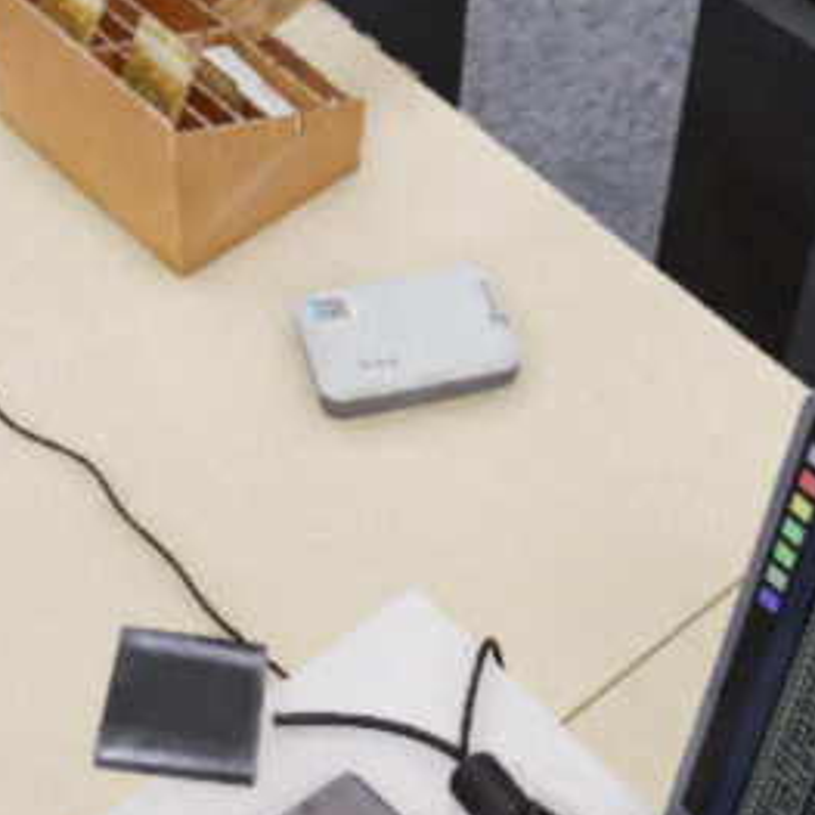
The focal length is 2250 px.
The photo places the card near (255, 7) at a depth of 1.4 meters.
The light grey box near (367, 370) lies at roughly 1.3 meters from the camera.
